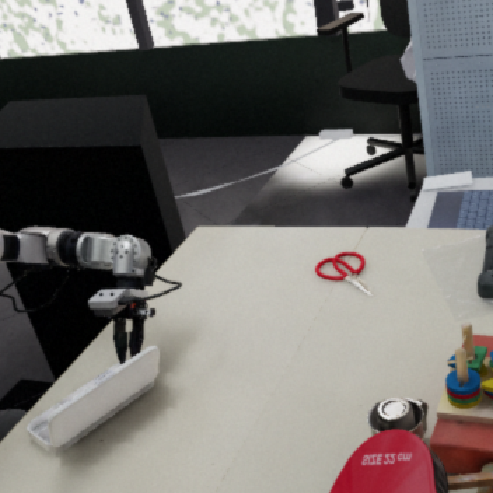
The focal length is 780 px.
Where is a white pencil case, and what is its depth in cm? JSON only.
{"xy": [114, 388], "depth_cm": 119.9}
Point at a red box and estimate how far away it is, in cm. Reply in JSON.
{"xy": [448, 439], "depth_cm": 101.3}
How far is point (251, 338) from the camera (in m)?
1.37
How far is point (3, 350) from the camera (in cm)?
293.1
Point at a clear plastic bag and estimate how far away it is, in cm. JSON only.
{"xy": [454, 262], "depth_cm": 146.5}
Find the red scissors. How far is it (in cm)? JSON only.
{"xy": [356, 278], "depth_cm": 147.5}
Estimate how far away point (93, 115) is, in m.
2.34
